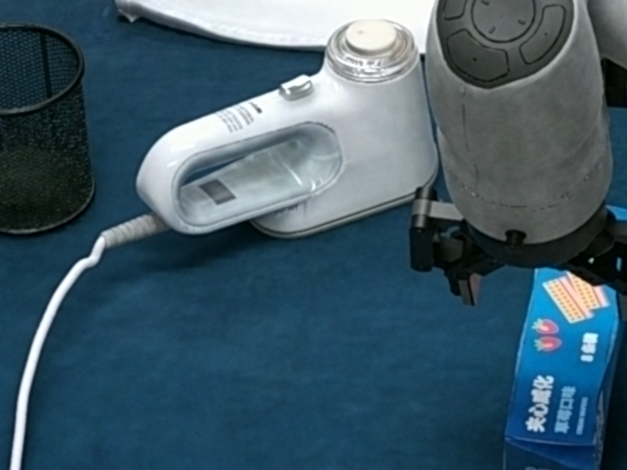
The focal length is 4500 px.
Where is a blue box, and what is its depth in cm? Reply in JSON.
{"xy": [549, 358], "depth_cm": 256.5}
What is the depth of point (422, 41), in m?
2.855
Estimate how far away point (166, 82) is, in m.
2.841
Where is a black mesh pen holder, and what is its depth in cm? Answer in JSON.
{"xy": [12, 204], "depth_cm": 270.9}
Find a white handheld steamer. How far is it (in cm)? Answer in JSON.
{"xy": [298, 171], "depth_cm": 271.4}
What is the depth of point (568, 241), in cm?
235.9
